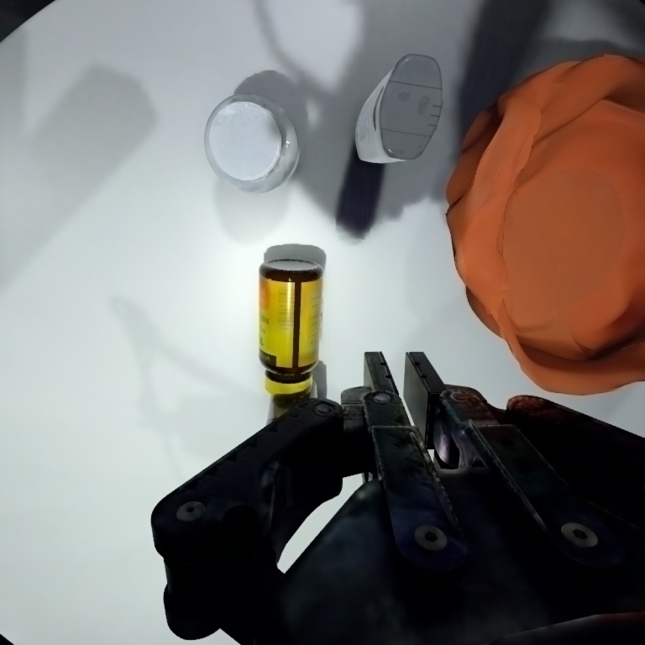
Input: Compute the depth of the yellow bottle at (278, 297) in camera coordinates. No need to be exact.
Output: approximately 30 cm
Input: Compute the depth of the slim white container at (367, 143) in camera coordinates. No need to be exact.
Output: approximately 25 cm
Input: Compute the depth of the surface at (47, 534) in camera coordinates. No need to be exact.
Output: approximately 43 cm
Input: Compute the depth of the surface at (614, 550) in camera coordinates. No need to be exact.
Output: approximately 7 cm
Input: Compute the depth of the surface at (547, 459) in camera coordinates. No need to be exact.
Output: approximately 12 cm
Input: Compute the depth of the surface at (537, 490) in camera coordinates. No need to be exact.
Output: approximately 8 cm
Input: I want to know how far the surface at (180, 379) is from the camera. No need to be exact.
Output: approximately 38 cm
